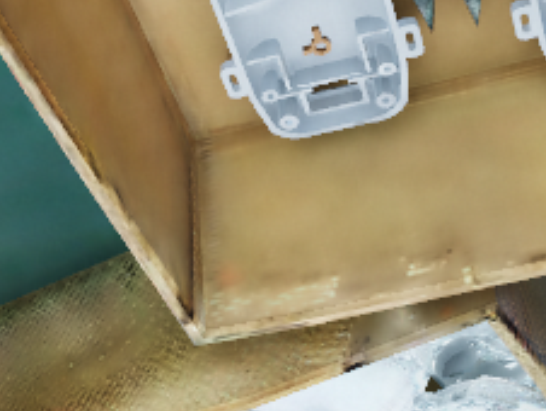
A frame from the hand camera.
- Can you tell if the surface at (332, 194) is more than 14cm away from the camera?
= yes
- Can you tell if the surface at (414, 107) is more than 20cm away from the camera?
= yes
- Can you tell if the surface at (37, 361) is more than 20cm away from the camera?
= yes
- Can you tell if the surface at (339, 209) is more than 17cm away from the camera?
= yes
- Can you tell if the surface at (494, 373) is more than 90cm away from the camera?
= no
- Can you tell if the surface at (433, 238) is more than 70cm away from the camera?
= no
